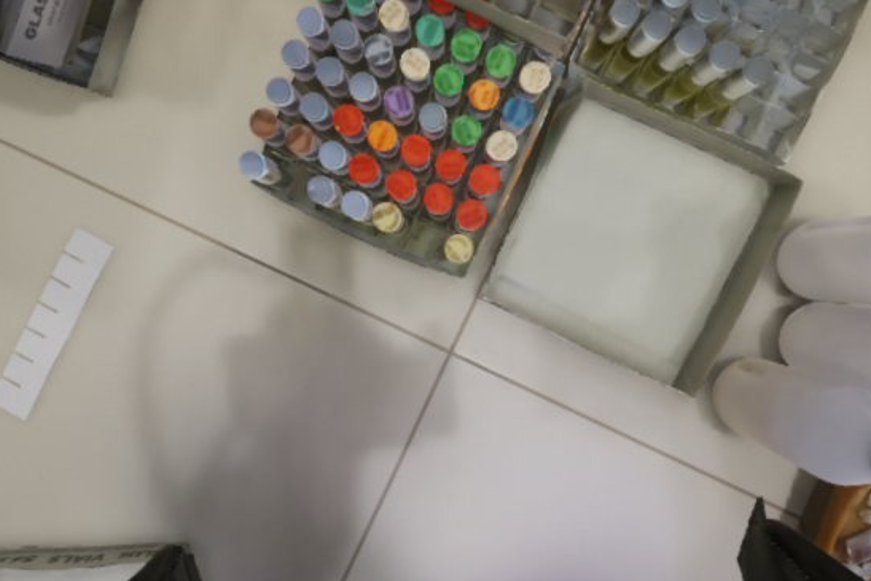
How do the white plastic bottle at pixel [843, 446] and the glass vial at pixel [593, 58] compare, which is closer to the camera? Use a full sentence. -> Of the white plastic bottle at pixel [843, 446] and the glass vial at pixel [593, 58], nearest the camera position is the white plastic bottle.
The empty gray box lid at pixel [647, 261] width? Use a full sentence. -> From the image, the width of the empty gray box lid at pixel [647, 261] is estimated at 15.5 cm.
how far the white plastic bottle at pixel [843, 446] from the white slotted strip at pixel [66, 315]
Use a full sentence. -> The distance from the white plastic bottle at pixel [843, 446] to the white slotted strip at pixel [66, 315] is 46.8 cm.
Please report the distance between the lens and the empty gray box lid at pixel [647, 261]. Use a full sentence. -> The depth of the empty gray box lid at pixel [647, 261] is 39.1 cm.
